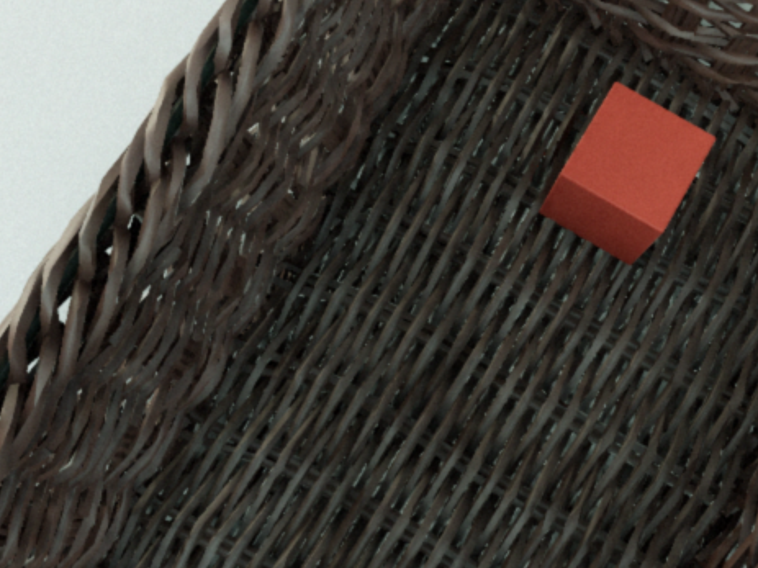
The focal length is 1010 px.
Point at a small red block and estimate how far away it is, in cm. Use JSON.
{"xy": [637, 174], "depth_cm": 24.5}
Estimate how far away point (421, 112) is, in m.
0.28
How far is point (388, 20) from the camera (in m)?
0.27
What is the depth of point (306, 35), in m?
0.24
